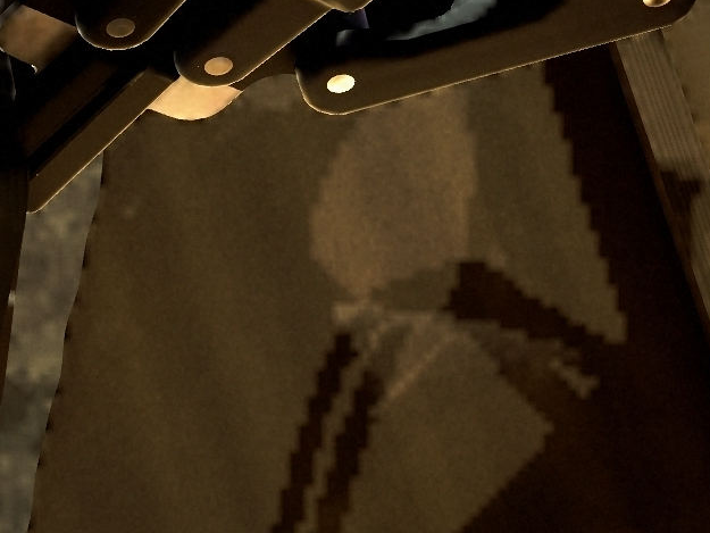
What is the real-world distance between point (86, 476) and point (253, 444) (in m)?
0.029

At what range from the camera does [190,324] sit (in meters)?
0.540

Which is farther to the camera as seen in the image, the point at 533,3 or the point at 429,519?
the point at 429,519

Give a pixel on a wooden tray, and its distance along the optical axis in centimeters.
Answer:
(699, 201), 51.9 centimeters

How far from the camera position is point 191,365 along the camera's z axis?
538 mm

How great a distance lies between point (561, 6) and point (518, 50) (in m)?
0.011

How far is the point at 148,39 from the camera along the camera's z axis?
439 mm

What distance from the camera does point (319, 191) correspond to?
54.6cm

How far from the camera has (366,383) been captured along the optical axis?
53.3cm

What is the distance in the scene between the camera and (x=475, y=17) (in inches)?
17.74

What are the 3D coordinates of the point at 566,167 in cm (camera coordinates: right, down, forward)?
(3.7, -1.7, 54.2)

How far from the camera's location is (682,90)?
52.6cm

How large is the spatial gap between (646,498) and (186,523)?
0.077m

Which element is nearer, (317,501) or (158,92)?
(158,92)

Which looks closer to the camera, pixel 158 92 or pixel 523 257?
pixel 158 92

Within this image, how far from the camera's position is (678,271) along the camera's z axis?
53.3 centimetres

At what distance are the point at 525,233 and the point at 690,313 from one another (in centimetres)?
3.2

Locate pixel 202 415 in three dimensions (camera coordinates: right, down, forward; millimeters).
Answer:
(-26, 25, 534)
